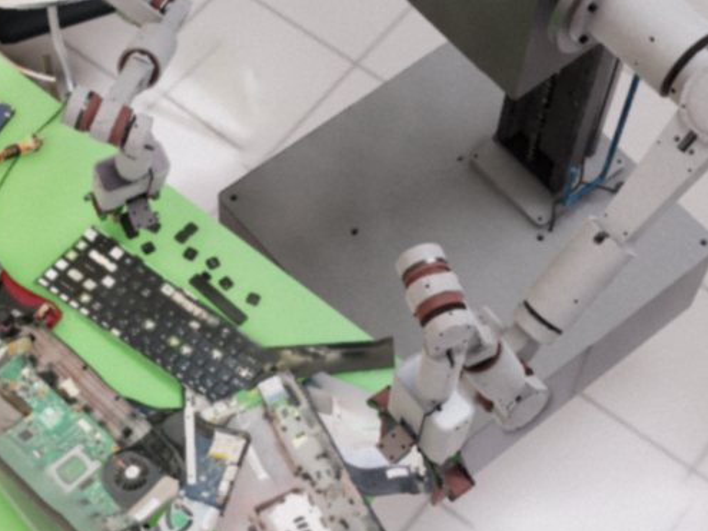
| measured distance the surface at (115, 501) to the blue circuit board at (200, 494) (feet) | 0.3 |
| point-to-point distance the surface at (331, 168)–the green motherboard at (93, 474) (feet) | 3.0 |
| measured depth of the green motherboard at (93, 474) (feet) | 6.4 |
| estimated depth of the blue circuit board at (200, 494) (feet) | 6.5 |
| camera depth of the surface at (614, 75) (feet) | 8.4 |
